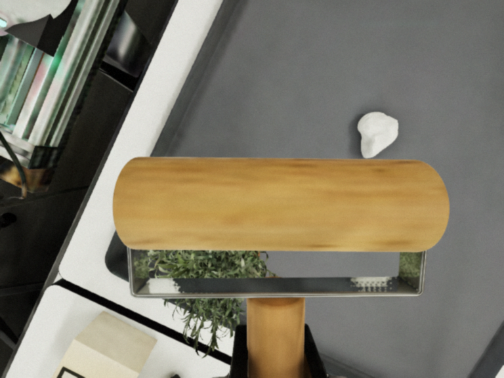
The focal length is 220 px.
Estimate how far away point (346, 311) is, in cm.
34.5
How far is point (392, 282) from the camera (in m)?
0.100
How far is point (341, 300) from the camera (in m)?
0.343
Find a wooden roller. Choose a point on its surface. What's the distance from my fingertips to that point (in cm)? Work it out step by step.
Where the fingertips would meet: pixel (271, 337), depth ≈ 11.7 cm
Wooden roller: pixel (210, 186), depth ≈ 7.6 cm
Ahead = object depth − fingertip depth = 7.6 − 11.7 = -4.1 cm
Right of the fingertips ≈ -2.5 cm
Down from the fingertips ≈ -8.1 cm
Total distance = √(ahead² + right² + down²) = √((-4.1)² + (-2.5)² + (-8.1)²) = 9.4 cm
